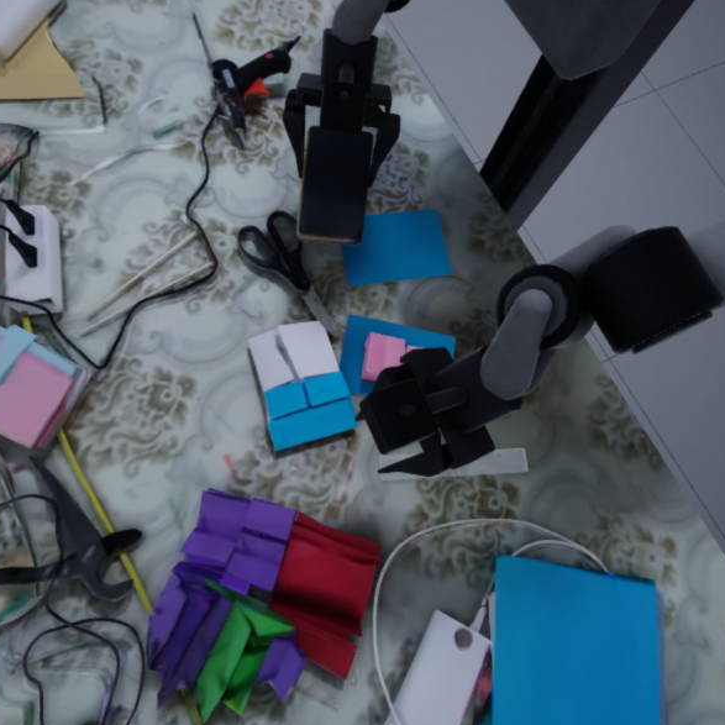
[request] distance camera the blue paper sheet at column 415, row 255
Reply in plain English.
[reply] It's roughly 0.686 m from the lens.
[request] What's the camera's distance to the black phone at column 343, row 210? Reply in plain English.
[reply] Approximately 0.595 m.
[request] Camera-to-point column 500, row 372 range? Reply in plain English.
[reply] The camera is 0.341 m from point column 500, row 372.
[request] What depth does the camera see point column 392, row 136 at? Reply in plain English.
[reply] Point column 392, row 136 sits about 0.556 m away.
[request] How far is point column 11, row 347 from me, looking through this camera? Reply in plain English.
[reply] Estimated at 0.516 m.
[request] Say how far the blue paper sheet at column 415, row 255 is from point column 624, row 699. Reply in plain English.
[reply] I get 0.608 m.
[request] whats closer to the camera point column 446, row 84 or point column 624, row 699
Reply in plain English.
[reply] That would be point column 624, row 699.
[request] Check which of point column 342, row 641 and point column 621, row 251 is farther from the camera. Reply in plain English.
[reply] Point column 342, row 641, it's more distant.
